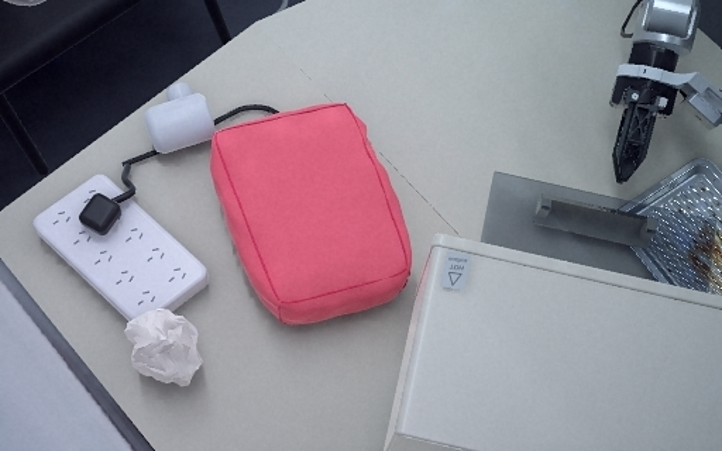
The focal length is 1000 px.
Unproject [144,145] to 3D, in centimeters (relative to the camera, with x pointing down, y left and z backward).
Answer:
(-8.6, 23.4, -108.1)

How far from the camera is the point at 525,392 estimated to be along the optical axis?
817 millimetres

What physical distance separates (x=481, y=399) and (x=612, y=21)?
1.814 feet

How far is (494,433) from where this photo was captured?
804 millimetres

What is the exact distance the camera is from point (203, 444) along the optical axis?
0.970m

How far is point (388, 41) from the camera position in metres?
1.142

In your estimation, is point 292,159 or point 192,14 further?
point 192,14

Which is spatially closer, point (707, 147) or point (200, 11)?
point (707, 147)

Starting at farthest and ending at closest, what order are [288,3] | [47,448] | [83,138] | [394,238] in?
[288,3], [83,138], [394,238], [47,448]

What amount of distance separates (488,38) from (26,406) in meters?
0.841

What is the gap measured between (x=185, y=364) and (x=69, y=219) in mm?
204

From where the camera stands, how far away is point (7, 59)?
1.562 metres

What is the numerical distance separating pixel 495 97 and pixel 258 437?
1.493ft

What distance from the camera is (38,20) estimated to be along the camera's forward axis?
158.9cm

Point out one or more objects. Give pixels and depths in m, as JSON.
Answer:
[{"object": "white power strip", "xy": [99, 226], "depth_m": 0.992}, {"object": "coral-pink fabric bag", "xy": [270, 192], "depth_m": 0.983}]

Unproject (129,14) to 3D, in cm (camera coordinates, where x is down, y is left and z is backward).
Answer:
(-42.6, 46.8, -202.0)

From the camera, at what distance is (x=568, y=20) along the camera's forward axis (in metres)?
1.163

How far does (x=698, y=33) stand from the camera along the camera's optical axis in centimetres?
116.6
